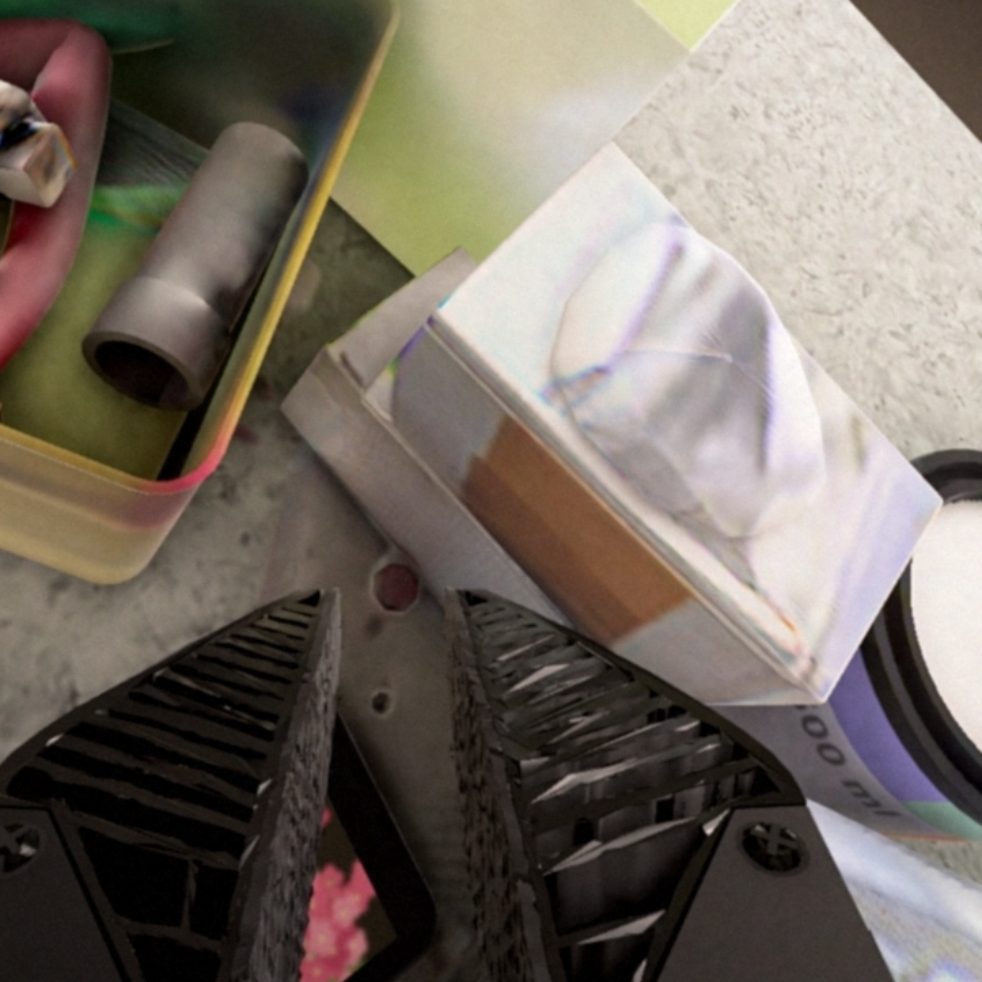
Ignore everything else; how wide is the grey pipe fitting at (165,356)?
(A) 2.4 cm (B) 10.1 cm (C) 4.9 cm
(A)
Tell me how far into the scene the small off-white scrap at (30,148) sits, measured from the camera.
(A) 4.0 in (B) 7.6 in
(B)
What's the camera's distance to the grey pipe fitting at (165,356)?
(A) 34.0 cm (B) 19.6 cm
(B)
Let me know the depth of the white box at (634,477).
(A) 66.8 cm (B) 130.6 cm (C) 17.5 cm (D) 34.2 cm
(C)
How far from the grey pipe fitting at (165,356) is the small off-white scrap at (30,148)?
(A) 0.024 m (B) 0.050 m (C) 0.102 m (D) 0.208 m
(B)
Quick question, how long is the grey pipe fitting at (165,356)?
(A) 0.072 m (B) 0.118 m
(A)
